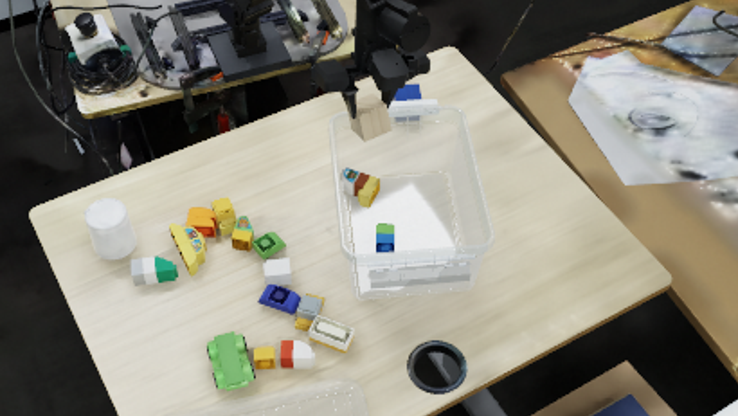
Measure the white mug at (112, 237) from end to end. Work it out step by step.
True size ≈ 10.6 cm
Endpoints: (100, 199), (120, 259)
Apparent size = sqrt((120 - 100)^2 + (259 - 199)^2) = 63 px
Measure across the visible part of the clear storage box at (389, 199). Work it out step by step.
True size ≈ 24.0 cm
Endpoints: (336, 205), (483, 190)
Apparent size = sqrt((483 - 336)^2 + (205 - 190)^2) = 148 px
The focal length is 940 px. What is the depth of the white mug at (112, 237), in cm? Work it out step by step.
Distance from the camera = focal length * true size / apparent size = 940 * 10.6 / 63 = 158.2 cm
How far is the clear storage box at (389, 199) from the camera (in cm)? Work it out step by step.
Distance from the camera = focal length * true size / apparent size = 940 * 24.0 / 148 = 152.4 cm
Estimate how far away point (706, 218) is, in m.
1.84
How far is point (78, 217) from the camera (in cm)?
164.0
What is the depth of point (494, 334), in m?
1.52
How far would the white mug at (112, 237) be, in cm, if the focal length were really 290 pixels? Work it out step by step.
Distance from the camera = focal length * true size / apparent size = 290 * 10.6 / 63 = 48.8 cm
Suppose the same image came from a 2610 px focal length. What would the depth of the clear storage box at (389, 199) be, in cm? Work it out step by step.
Distance from the camera = focal length * true size / apparent size = 2610 * 24.0 / 148 = 423.2 cm
